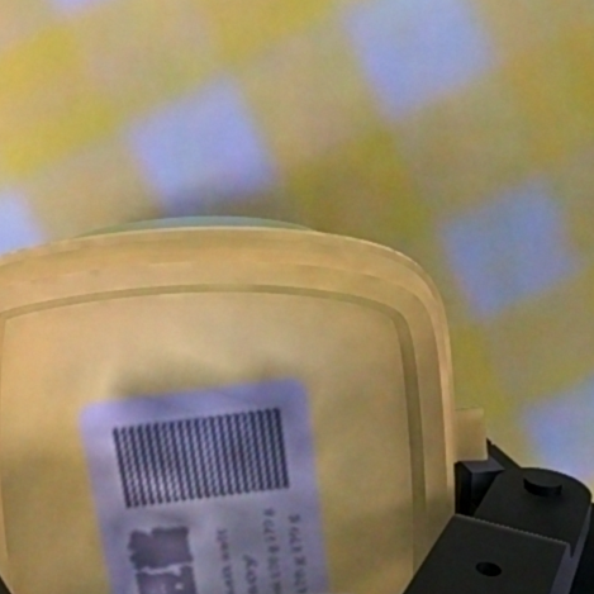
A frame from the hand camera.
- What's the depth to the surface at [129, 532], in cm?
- Approx. 11.4 cm
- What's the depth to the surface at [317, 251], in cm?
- Approx. 10.6 cm
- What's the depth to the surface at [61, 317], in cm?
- Approx. 10.4 cm
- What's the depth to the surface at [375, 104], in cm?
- Approx. 18.6 cm
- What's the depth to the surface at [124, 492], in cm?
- Approx. 11.2 cm
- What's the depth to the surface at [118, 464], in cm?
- Approx. 11.1 cm
